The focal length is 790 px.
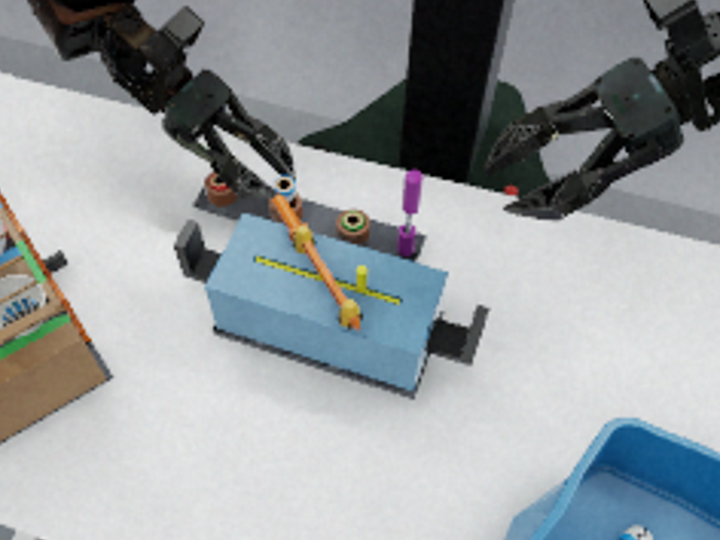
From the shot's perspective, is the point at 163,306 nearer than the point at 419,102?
Yes

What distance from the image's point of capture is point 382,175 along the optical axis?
3.520 ft

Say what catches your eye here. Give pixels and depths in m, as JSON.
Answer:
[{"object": "blue rectangular box", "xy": [315, 327], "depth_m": 0.836}]

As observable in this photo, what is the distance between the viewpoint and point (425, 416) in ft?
2.891

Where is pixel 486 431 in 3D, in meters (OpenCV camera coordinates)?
(0.138, 0.181, 0.873)

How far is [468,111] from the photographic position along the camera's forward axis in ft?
4.944

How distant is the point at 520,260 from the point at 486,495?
0.307 meters

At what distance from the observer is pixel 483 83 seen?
56.97 inches

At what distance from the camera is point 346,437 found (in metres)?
0.865

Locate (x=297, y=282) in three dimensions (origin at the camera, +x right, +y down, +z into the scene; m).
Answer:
(-0.070, 0.015, 0.853)

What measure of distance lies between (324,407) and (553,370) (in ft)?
0.874

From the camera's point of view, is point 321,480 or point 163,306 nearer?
point 321,480

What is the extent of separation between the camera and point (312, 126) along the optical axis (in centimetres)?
217.4

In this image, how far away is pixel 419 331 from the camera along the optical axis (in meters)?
0.822

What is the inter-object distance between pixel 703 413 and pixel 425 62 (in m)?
0.812

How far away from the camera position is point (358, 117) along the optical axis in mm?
1772

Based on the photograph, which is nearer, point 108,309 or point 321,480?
point 321,480

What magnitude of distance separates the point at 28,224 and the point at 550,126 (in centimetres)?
66.9
